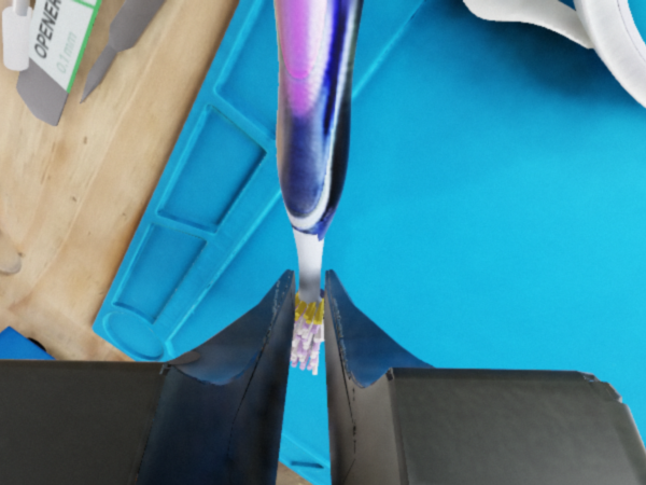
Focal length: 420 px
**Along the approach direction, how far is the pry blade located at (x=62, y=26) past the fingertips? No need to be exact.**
7 centimetres

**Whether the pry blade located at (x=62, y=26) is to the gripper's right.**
no

